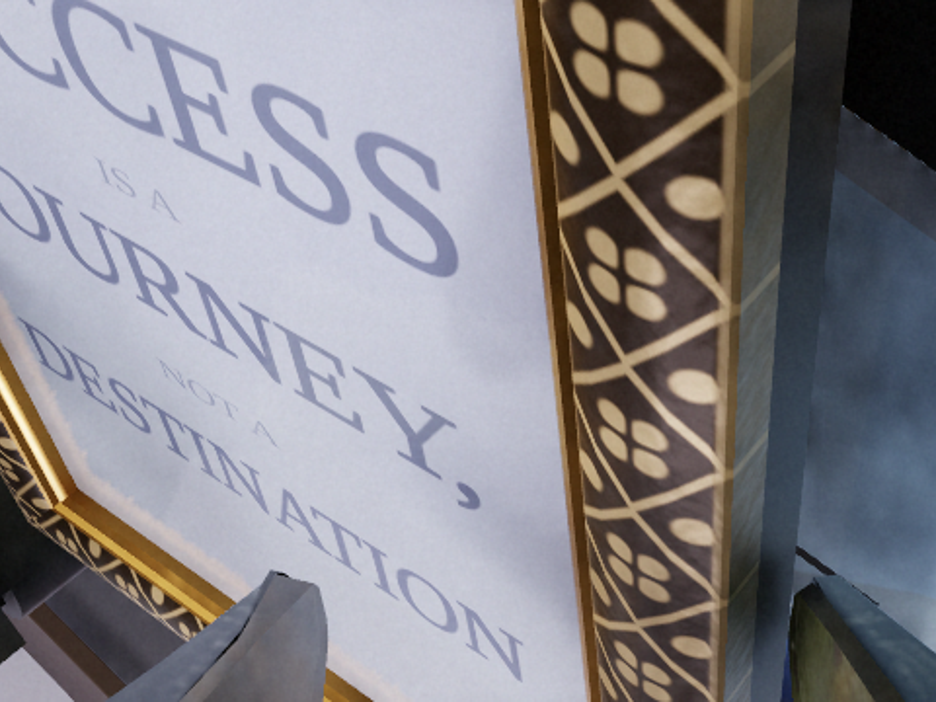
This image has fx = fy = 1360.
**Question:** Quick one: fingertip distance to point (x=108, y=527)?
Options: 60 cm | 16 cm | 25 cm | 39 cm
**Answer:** 16 cm

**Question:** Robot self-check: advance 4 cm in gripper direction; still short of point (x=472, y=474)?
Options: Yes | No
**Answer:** No

